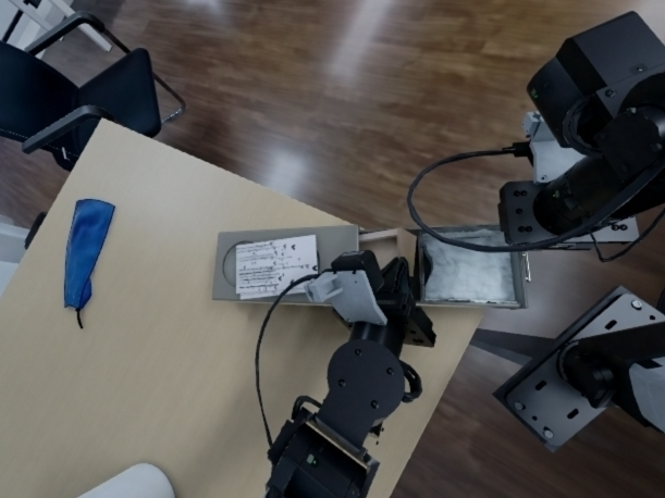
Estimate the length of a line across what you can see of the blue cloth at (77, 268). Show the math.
True size ~ 26.6 cm
Edges: (68, 306), (96, 200)
Size in the image = sqrt((96 - 68)**2 + (306 - 200)**2) = 110 px
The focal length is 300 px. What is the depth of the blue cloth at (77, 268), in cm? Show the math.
Distance = focal length * true size / size in the image = 300 * 26.6 / 110 = 72.5 cm
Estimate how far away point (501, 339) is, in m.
0.65
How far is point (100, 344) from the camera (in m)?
0.66
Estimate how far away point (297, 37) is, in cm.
163.6
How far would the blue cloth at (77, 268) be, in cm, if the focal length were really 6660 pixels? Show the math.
Distance = focal length * true size / size in the image = 6660 * 26.6 / 110 = 1610.5 cm
